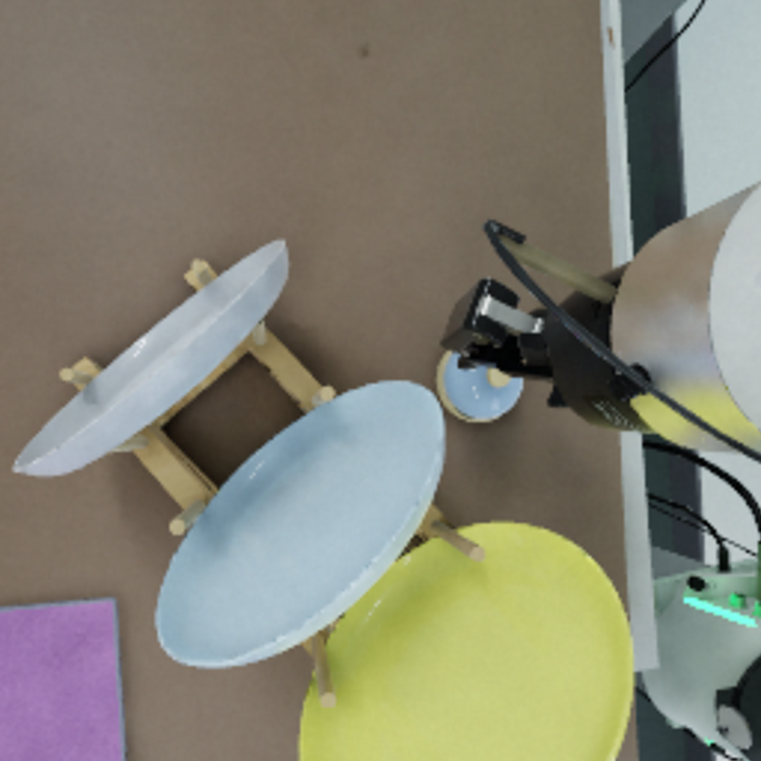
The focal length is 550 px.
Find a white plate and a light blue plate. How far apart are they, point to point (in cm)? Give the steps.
White plate: at (230, 316), depth ≈ 23.7 cm
Light blue plate: at (269, 530), depth ≈ 31.4 cm
Offset across the image ≈ 10.5 cm
Depth offset = 31.4 - 23.7 = 7.7 cm
Distance = sqrt(offset across the image^2 + depth offset^2) = sqrt(10.5^2 + 7.7^2) = 13.0 cm
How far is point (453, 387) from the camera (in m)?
0.413
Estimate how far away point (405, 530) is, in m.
0.220
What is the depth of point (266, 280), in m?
0.254
